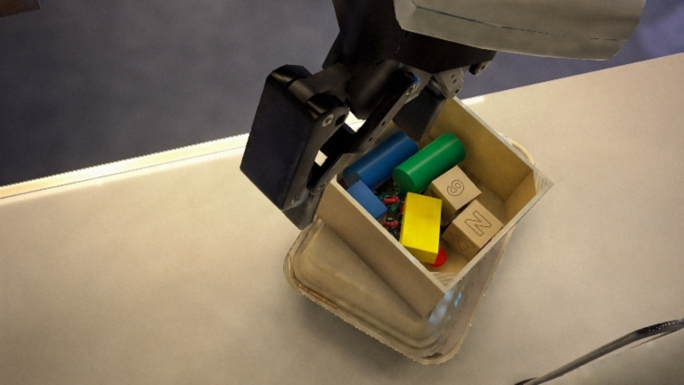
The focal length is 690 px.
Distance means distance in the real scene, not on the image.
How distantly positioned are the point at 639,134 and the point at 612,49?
59.9 cm

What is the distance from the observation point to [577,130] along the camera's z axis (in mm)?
717

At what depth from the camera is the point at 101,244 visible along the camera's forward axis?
57.5 cm

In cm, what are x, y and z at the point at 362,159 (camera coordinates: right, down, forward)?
(1.6, -2.6, 54.0)

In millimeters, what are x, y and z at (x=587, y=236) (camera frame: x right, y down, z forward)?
(237, 43, 663)

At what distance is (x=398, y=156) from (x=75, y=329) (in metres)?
0.290

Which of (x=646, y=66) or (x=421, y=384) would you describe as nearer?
(x=421, y=384)

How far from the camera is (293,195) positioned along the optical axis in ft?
0.931

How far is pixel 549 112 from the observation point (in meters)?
0.720

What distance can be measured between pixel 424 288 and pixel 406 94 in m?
0.225

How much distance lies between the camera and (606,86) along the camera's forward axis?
0.750m

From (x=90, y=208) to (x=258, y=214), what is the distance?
0.470 feet

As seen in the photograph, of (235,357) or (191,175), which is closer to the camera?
(235,357)

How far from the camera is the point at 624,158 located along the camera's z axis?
2.338 feet

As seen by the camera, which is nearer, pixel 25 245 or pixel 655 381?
pixel 655 381

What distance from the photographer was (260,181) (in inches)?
11.25

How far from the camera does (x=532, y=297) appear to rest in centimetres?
62.5
